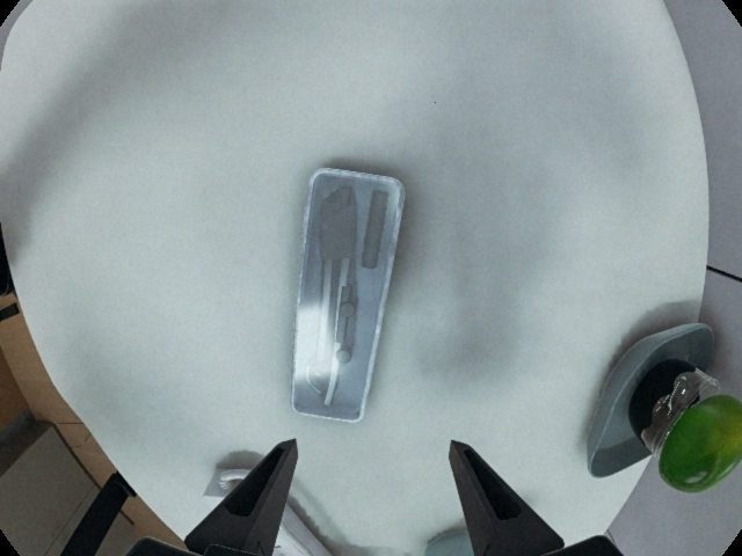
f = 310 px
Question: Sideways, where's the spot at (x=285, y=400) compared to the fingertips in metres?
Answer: About 0.051 meters left.

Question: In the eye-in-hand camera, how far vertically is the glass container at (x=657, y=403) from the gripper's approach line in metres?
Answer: Offset is 0.013 meters down.

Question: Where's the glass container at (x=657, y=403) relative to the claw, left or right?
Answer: Right, as far as I can tell.

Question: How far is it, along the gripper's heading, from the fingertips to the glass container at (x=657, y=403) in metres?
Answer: 0.014 meters ahead.

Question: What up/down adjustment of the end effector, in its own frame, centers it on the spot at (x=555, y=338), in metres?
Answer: It's 0.036 meters up in the gripper's frame.

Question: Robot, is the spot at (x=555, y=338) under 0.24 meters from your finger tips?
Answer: Yes

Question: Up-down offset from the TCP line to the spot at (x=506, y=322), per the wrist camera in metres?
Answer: Move 0.048 meters up.

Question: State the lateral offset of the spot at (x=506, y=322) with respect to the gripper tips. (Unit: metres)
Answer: About 0.071 meters right, I think.

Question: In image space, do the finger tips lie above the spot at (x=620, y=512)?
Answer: Yes.

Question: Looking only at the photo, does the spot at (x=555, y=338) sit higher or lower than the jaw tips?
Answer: In the photo, the spot at (x=555, y=338) appears higher than the jaw tips.

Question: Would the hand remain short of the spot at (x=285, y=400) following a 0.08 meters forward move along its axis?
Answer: No

